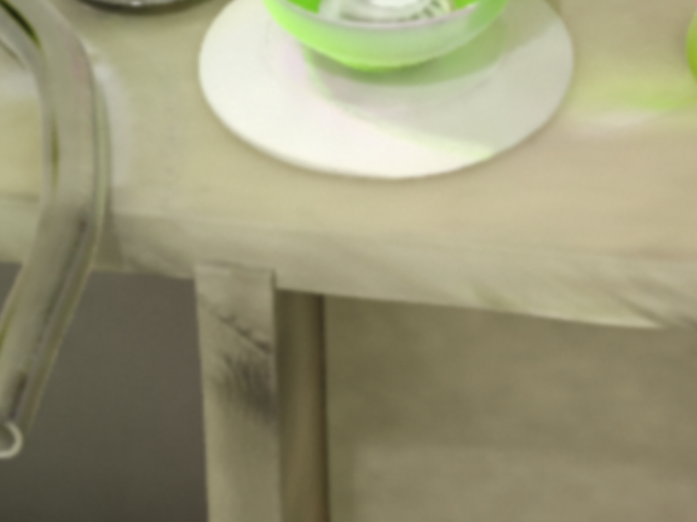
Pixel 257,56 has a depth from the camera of 7.2 feet.
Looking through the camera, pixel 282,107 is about 7.1 feet away.
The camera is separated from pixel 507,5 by 7.3 feet.
